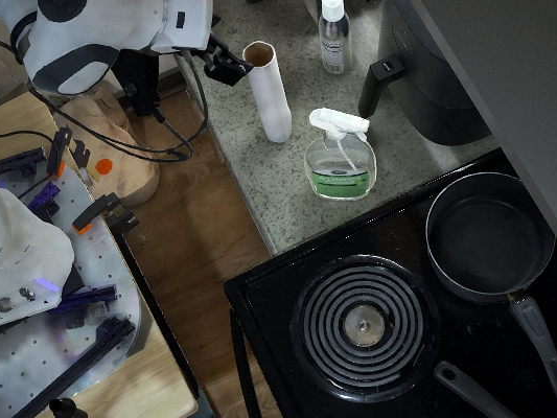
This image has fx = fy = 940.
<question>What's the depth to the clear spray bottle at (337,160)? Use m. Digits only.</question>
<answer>1.46</answer>
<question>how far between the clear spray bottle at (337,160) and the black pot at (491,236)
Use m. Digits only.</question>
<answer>0.28</answer>
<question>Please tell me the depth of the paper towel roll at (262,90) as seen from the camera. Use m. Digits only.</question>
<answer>1.46</answer>
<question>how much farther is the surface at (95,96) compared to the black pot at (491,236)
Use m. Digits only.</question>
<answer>0.93</answer>
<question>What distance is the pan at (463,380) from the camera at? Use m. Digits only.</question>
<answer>1.33</answer>
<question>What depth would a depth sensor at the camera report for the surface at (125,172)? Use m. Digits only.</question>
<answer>2.31</answer>
